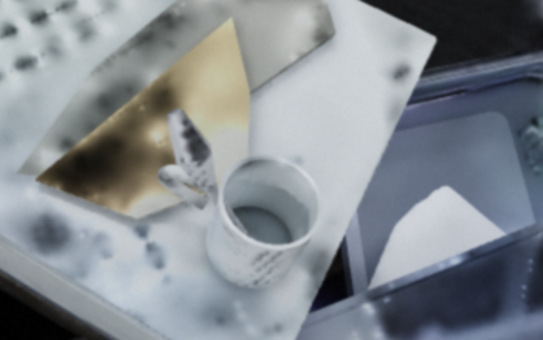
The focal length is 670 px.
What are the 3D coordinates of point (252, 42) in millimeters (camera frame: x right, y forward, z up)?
(-16, 573, 109)

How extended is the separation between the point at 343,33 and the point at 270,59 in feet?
0.25

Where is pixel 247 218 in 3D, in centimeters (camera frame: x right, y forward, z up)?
(-1.9, 52.4, -3.7)

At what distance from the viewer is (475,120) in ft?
3.92

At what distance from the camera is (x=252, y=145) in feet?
1.79

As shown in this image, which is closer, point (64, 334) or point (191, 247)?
point (191, 247)

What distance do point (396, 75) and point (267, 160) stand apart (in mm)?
189

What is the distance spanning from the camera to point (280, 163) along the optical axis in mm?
462

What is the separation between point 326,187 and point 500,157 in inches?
28.22

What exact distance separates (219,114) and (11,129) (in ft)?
0.55

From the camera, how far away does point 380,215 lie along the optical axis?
3.641ft

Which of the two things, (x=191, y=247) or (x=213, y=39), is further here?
(x=213, y=39)

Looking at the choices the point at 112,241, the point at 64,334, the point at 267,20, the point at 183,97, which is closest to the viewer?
the point at 112,241

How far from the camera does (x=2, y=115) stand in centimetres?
52.0

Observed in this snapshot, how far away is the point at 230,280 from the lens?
19.69 inches

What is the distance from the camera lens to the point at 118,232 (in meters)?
0.50

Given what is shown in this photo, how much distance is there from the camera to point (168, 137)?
0.52m
